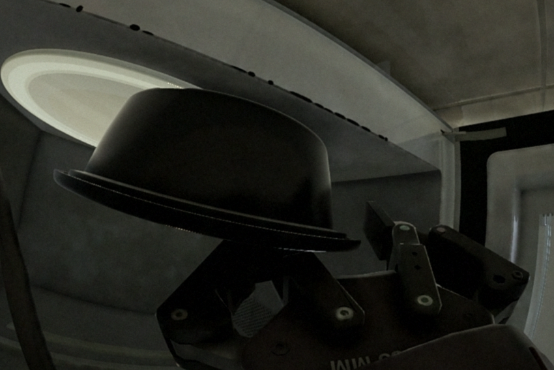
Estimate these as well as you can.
Distance from the jaw tips to the round off-white dish near (90,115) along the approach axis? Answer in a sentence. Answer: Looking down the gripper's axis, the fingertips are behind the round off-white dish near (90,115) by 1 inch.
Distance from the jaw tips to point (79,144) along the approach axis? Answer in a sentence. Answer: Looking down the gripper's axis, the fingertips are behind point (79,144) by 6 inches.
Exercise: find the lateral displacement from the fingertips to the round off-white dish near (90,115). Answer in a sentence. Answer: The side-to-side move that centers the gripper on the round off-white dish near (90,115) is 7 inches to the left.
Point (79,144): left or right of the hand? Answer in a sentence. Answer: For alignment with point (79,144), the direction of travel is left.
sideways move needed to align with point (381,194)? Answer in a sentence. Answer: The lateral shift required before the jaws line up with point (381,194) is 2 inches to the right.
Must the jaws be moved left so they line up with point (10,117)? (Y/N) Answer: Y
